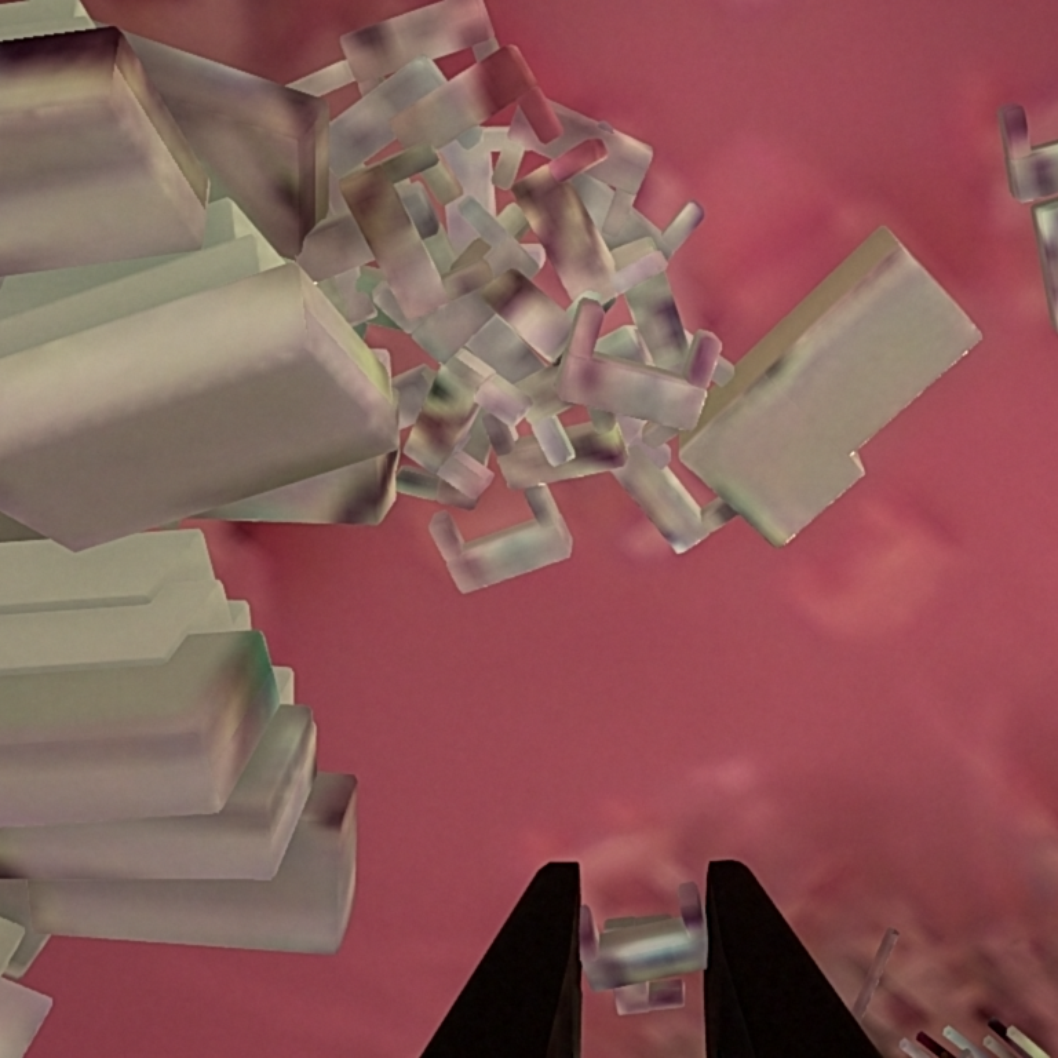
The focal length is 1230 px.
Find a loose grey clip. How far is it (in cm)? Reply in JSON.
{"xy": [619, 963], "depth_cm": 10.3}
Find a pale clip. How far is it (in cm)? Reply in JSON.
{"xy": [668, 390], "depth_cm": 9.3}
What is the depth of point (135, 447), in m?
0.063
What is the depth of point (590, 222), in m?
0.094
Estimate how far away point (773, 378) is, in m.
0.097
